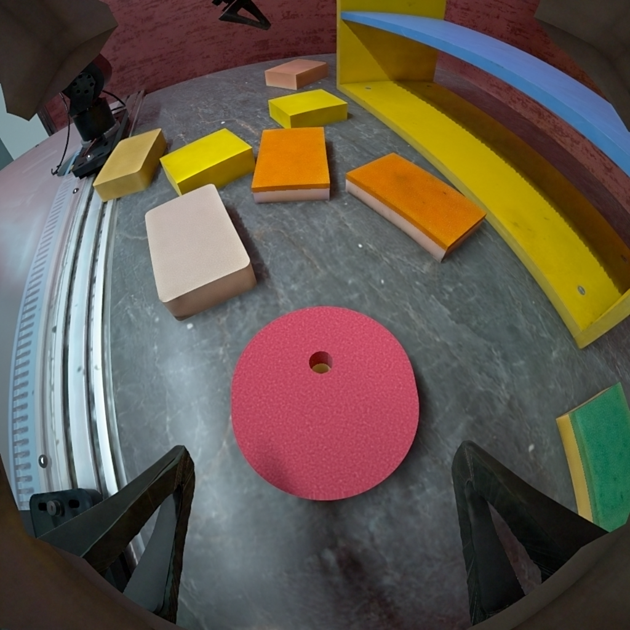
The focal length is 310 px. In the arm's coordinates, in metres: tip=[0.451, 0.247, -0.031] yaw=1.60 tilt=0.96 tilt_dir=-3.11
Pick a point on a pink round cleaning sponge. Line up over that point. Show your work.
Pink round cleaning sponge: at (287, 418)
Spot straight below the gripper: (324, 466)
Offset right in the image ≈ -0.018 m
Offset up in the image ≈ 0.024 m
Image right, in the arm's axes = (cos(yaw), sin(yaw)) = (cos(1.60), sin(1.60)) = (-0.029, 1.000)
Image up, in the arm's axes = (-sin(yaw), cos(yaw)) = (-1.000, -0.029)
Move = offset right × image right + offset up × image up = -0.018 × (-0.029, 1.000) + 0.024 × (-1.000, -0.029) = (-0.023, -0.019) m
Goal = tip + move = (0.451, 0.247) + (-0.023, -0.019) = (0.428, 0.228) m
Distance to move = √((-0.023)² + (-0.019)²) = 0.030 m
Lined up to begin with (within 0.02 m)? 0.030 ≥ 0.02, so no
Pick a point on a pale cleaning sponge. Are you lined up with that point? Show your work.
Pale cleaning sponge: at (186, 275)
Spot straight below the gripper: (324, 466)
Offset right in the image ≈ -0.096 m
Offset up in the image ≈ 0.120 m
Image right, in the arm's axes = (cos(yaw), sin(yaw)) = (cos(1.60), sin(1.60)) = (-0.029, 1.000)
Image up, in the arm's axes = (-sin(yaw), cos(yaw)) = (-1.000, -0.029)
Move = offset right × image right + offset up × image up = -0.096 × (-0.029, 1.000) + 0.120 × (-1.000, -0.029) = (-0.117, -0.099) m
Goal = tip + move = (0.451, 0.247) + (-0.117, -0.099) = (0.334, 0.148) m
Distance to move = √((-0.117)² + (-0.099)²) = 0.153 m
Lined up (within 0.02 m)? 0.153 ≥ 0.02, so no
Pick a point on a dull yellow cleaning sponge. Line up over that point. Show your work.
Dull yellow cleaning sponge: at (115, 175)
Spot straight below the gripper: (324, 466)
Offset right in the image ≈ -0.235 m
Offset up in the image ≈ 0.275 m
Image right, in the arm's axes = (cos(yaw), sin(yaw)) = (cos(1.60), sin(1.60)) = (-0.029, 1.000)
Image up, in the arm's axes = (-sin(yaw), cos(yaw)) = (-1.000, -0.029)
Move = offset right × image right + offset up × image up = -0.235 × (-0.029, 1.000) + 0.275 × (-1.000, -0.029) = (-0.268, -0.243) m
Goal = tip + move = (0.451, 0.247) + (-0.268, -0.243) = (0.183, 0.004) m
Distance to move = √((-0.268)² + (-0.243)²) = 0.362 m
Lined up to begin with (within 0.02 m)? 0.362 ≥ 0.02, so no
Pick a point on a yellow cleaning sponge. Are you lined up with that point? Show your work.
Yellow cleaning sponge: at (224, 154)
Spot straight below the gripper: (324, 466)
Offset right in the image ≈ -0.096 m
Offset up in the image ≈ 0.273 m
Image right, in the arm's axes = (cos(yaw), sin(yaw)) = (cos(1.60), sin(1.60)) = (-0.029, 1.000)
Image up, in the arm's axes = (-sin(yaw), cos(yaw)) = (-1.000, -0.029)
Move = offset right × image right + offset up × image up = -0.096 × (-0.029, 1.000) + 0.273 × (-1.000, -0.029) = (-0.270, -0.104) m
Goal = tip + move = (0.451, 0.247) + (-0.270, -0.104) = (0.181, 0.143) m
Distance to move = √((-0.270)² + (-0.104)²) = 0.289 m
Lined up (within 0.02 m)? 0.289 ≥ 0.02, so no
